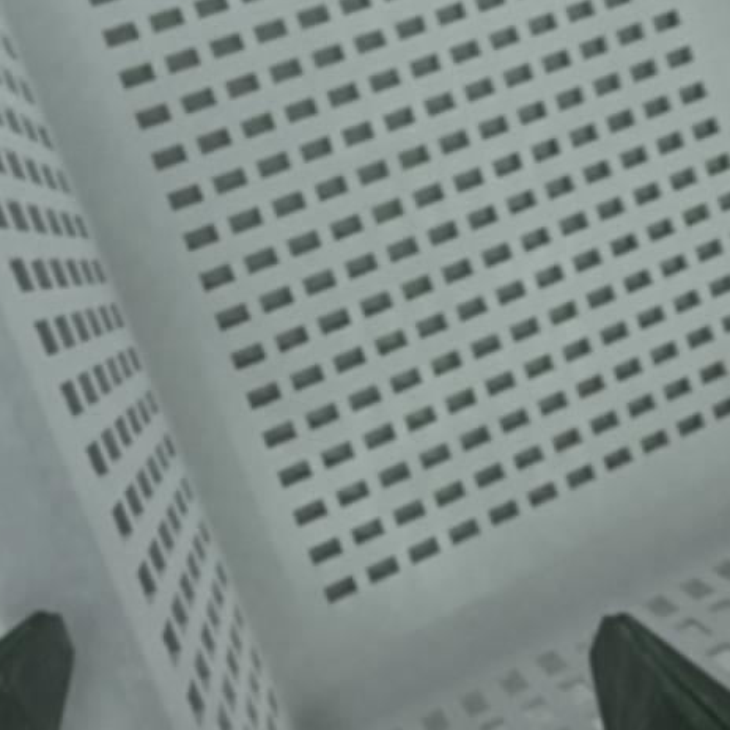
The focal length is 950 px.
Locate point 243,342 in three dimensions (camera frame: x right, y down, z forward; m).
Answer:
(-0.033, -0.006, 0.250)

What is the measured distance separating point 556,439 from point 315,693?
0.097 m

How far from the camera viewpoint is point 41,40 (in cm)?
23.2

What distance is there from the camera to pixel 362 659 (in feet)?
0.858

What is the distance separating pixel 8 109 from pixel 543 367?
0.528 ft

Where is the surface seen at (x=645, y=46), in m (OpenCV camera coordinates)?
(0.082, -0.094, 0.275)

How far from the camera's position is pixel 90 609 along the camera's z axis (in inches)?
5.53

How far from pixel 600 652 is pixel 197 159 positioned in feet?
0.553

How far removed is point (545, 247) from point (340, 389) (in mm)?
72

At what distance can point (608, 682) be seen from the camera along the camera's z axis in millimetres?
119

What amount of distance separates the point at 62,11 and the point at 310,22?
2.61 inches

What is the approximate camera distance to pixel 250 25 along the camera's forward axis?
0.808 feet

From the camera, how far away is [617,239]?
11.04 inches

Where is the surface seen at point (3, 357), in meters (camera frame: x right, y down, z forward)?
(-0.053, -0.001, 0.136)

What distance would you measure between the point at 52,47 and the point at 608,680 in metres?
0.198

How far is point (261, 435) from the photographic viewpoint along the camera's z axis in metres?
0.257

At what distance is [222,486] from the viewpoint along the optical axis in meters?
0.248

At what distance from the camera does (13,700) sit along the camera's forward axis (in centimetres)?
10.2
